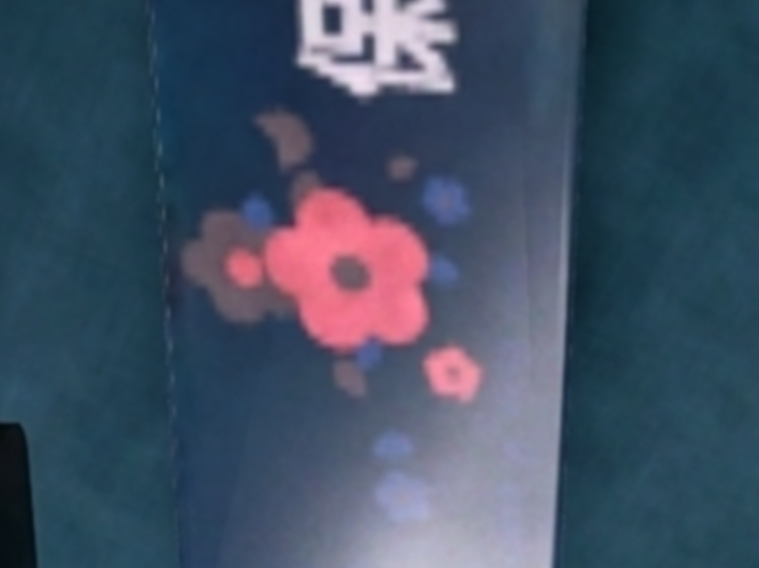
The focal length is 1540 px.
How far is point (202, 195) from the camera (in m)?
0.194
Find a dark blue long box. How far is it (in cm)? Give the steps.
Location: (312, 156)
Edge pixels: (156, 141), (580, 141)
Apparent size = 580 - 156 = 424 px
Physical size ≈ 5.3 cm
Distance from the camera = focal length × physical size / apparent size = 1540 × 5.3 / 424 = 19.2 cm
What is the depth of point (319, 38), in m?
0.187
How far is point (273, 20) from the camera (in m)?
0.187
